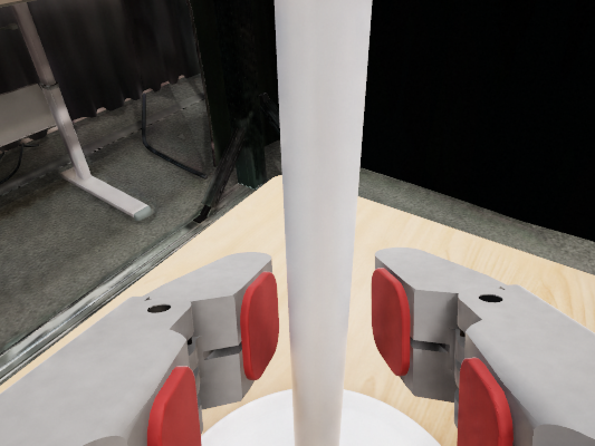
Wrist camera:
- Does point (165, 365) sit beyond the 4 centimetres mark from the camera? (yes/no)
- yes
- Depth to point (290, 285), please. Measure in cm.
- Seen from the camera, point (290, 285) lies at a depth of 12.4 centimetres.
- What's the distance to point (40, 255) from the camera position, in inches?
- Point (40, 255) appears at a camera distance of 56.5 inches.
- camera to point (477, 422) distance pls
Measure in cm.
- Point (477, 422) has a depth from the camera of 8.6 centimetres.
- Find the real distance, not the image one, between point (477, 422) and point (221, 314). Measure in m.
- The Euclidean distance from point (477, 422) to point (221, 314) measures 0.072 metres.
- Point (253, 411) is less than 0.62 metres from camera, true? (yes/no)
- yes
